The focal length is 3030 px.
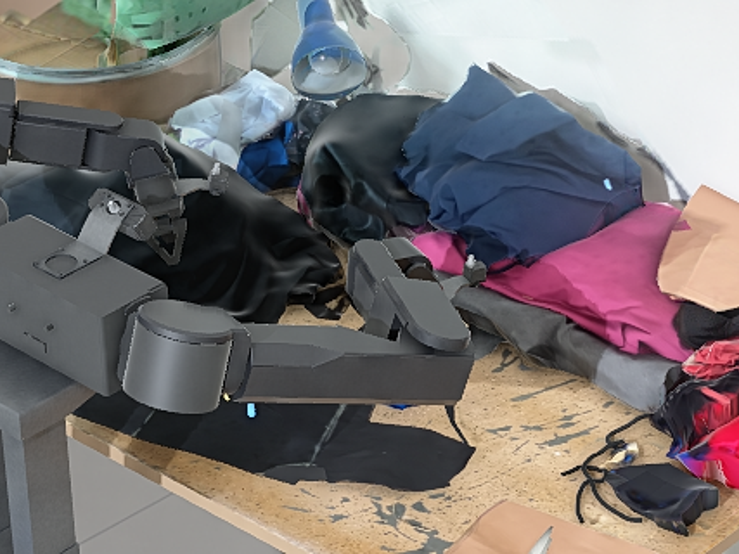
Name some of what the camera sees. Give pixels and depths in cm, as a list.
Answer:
- folded grey fabric (658,373): 421.5 cm
- folded pink fabric (599,272): 433.3 cm
- navy blue fabric (533,196): 440.1 cm
- black fabric (367,173): 452.4 cm

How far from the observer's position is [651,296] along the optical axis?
14.056 ft

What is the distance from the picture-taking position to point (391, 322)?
12.845 feet

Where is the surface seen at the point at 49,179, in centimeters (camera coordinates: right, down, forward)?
(-48.7, -14.9, 460.2)

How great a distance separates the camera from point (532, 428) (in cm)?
420.2

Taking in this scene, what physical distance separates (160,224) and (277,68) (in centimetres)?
84.8

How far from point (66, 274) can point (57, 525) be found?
13.14 inches

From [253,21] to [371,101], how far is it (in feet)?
1.473

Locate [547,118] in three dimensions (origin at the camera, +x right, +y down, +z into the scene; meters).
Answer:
(0.265, -0.236, 4.507)

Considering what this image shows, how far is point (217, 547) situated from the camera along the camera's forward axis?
5301mm

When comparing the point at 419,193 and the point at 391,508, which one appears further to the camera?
the point at 419,193

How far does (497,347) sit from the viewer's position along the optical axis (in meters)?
4.381

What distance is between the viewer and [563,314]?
4.312 meters

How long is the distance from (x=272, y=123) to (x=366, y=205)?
1.009 ft

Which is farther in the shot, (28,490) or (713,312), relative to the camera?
(713,312)

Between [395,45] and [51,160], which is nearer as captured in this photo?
[51,160]

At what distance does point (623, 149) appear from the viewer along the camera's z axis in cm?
447.1

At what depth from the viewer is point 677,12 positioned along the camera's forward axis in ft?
14.343
